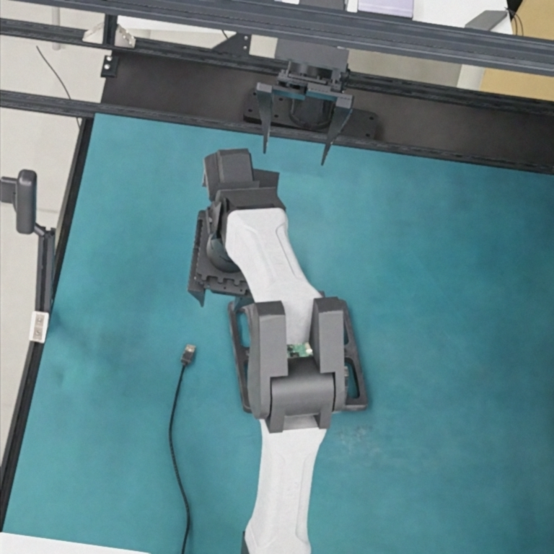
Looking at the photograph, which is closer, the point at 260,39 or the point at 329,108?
the point at 329,108

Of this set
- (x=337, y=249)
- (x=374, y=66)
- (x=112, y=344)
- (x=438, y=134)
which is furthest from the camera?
(x=374, y=66)

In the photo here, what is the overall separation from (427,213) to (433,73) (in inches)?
57.39

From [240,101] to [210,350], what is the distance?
1.707 feet

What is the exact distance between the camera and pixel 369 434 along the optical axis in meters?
2.452

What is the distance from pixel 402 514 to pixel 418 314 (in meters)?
0.349

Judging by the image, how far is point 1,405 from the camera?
132.31 inches

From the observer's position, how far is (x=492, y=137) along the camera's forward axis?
9.531 ft

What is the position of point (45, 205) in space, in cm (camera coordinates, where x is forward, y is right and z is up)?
(372.7, -45.5, 13.9)

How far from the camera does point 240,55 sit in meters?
2.936

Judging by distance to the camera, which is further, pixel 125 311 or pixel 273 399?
pixel 125 311

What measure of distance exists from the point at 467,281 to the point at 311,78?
44.4cm

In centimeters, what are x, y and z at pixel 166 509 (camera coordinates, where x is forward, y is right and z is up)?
(232.7, -13.6, -28.5)

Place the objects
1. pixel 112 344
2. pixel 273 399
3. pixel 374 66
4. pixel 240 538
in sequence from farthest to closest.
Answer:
pixel 374 66 → pixel 112 344 → pixel 240 538 → pixel 273 399

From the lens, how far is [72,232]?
2.642 metres

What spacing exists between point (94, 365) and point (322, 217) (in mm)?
441

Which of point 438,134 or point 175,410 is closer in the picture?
point 175,410

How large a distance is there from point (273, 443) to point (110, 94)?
1009 millimetres

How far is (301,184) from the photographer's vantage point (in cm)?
277.0

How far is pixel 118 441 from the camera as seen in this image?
2.392 metres

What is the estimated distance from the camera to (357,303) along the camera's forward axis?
2.615 metres

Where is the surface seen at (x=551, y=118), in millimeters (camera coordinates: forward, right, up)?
(2955, 427, 246)

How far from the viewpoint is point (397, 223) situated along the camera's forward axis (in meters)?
2.737
